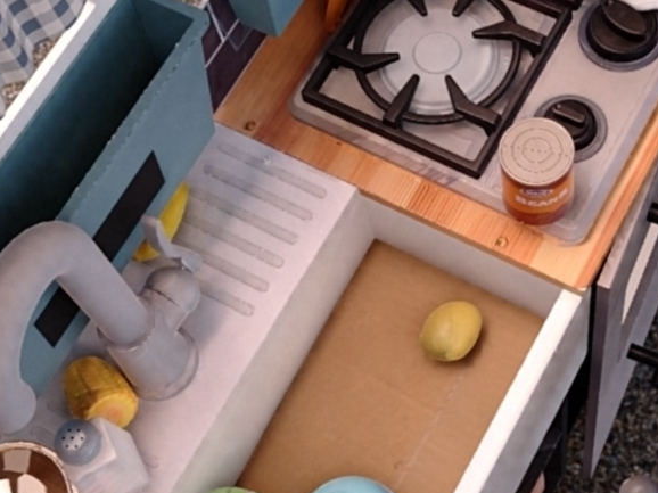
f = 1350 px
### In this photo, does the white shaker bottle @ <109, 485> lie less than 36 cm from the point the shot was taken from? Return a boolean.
false

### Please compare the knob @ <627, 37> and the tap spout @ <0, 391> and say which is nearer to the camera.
tap spout

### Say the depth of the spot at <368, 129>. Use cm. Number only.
87

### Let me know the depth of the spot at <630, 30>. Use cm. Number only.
85

